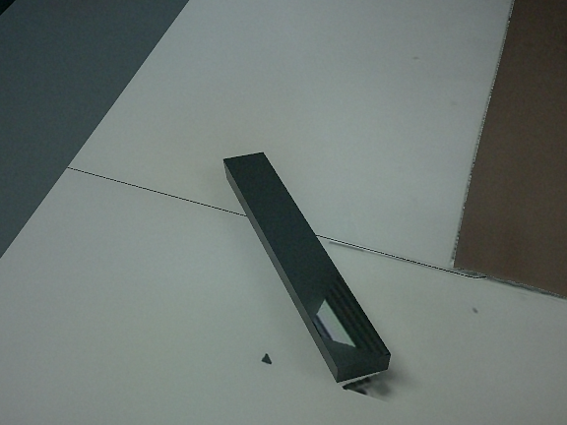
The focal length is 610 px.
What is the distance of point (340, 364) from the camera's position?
56.2 cm

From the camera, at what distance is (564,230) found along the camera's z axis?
673 millimetres

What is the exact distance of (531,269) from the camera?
0.644 m

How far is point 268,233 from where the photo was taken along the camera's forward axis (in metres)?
0.653

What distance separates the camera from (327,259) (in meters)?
0.630

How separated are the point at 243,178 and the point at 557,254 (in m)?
0.351

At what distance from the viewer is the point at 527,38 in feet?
2.845

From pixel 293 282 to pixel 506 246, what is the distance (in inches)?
9.38

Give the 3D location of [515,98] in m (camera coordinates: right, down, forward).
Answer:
(0.301, -0.148, 0.798)

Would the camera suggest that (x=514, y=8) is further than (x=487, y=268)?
Yes

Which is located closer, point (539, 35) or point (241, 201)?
point (241, 201)

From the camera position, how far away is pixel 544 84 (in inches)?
31.86

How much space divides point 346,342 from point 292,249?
0.383 feet

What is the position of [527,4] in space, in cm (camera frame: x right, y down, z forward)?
(36.1, -30.9, 91.2)

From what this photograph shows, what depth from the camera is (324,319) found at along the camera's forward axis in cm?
59.0

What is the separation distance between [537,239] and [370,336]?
0.231 m

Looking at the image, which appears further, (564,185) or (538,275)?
(564,185)
